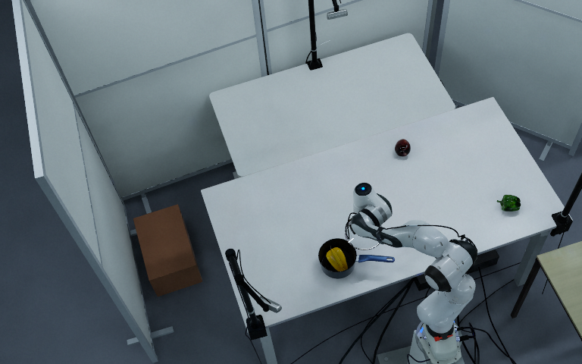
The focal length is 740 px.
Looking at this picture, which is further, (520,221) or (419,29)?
(419,29)

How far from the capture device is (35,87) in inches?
111.93

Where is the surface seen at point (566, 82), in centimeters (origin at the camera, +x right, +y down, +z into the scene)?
(153.0, -55.3, 411.3)

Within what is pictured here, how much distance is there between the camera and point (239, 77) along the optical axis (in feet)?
13.254

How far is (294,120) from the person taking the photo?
3.901 meters

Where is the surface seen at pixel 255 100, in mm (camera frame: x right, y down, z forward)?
(-190, -439, 3995)

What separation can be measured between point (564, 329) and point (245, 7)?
7.813ft

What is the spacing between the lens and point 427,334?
3245 mm

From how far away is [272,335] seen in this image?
4.060 meters

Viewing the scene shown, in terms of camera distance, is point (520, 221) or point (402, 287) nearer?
point (520, 221)

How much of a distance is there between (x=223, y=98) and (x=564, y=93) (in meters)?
1.916

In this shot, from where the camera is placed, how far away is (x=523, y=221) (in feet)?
11.430

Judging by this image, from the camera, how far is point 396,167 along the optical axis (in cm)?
369.5

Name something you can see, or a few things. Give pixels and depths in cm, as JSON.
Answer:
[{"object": "green bell pepper", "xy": [509, 206], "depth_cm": 346.2}, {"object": "yellow star fruit", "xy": [334, 255], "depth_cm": 336.2}]

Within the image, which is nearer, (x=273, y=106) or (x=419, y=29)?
(x=273, y=106)

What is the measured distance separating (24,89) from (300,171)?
1449 mm

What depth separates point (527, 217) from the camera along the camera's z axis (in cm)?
349.4

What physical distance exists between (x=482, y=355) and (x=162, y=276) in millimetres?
1769
